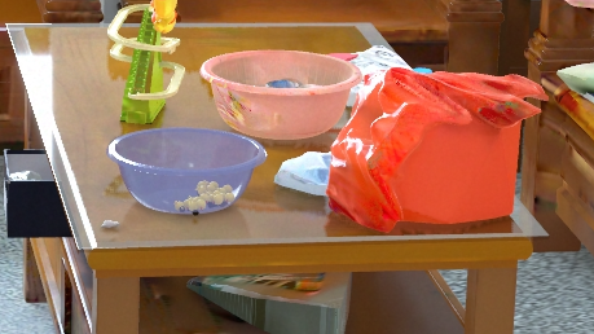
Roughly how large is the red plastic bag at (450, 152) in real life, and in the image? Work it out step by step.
Actual size ≈ 27.3 cm
Edges: (331, 146), (517, 156)
Apparent size = √((517 − 331)² + (156 − 146)²) = 186 px
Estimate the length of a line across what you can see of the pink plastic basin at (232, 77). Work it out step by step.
Actual size ≈ 21.5 cm
Edges: (213, 95), (349, 95)
Apparent size = 349 − 213 = 136 px
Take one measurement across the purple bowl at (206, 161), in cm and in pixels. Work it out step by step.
Actual size ≈ 19.2 cm
Edges: (120, 170), (253, 170)
Apparent size = 253 − 120 = 133 px
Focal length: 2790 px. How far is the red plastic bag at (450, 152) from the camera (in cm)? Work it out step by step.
Distance = focal length × actual size / apparent size = 2790 × 27.3 / 186 = 409.5 cm
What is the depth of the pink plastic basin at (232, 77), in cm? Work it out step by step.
Distance = focal length × actual size / apparent size = 2790 × 21.5 / 136 = 441.1 cm
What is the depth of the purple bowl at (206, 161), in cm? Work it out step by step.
Distance = focal length × actual size / apparent size = 2790 × 19.2 / 133 = 402.8 cm
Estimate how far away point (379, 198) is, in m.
3.98
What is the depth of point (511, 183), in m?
4.09
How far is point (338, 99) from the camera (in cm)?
441.1
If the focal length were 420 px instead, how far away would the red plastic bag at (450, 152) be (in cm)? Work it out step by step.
Distance = focal length × actual size / apparent size = 420 × 27.3 / 186 = 61.6 cm
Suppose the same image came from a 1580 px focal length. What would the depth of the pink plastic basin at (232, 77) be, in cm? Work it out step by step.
Distance = focal length × actual size / apparent size = 1580 × 21.5 / 136 = 249.8 cm
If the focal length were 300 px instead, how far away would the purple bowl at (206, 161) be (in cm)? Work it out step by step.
Distance = focal length × actual size / apparent size = 300 × 19.2 / 133 = 43.3 cm
